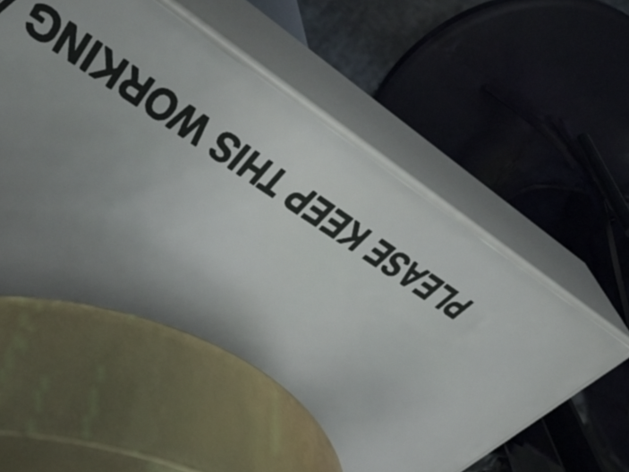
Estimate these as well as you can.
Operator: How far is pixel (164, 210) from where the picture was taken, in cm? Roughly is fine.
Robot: Around 13 centimetres.
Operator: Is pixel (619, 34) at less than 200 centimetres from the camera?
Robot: Yes.
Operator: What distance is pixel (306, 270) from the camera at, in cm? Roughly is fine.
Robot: Around 14 centimetres.
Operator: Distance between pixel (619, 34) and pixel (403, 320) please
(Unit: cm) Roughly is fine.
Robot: Around 83 centimetres.
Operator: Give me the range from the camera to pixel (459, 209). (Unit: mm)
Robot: Around 136 millimetres.
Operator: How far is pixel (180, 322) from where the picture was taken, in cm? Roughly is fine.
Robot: Around 15 centimetres.
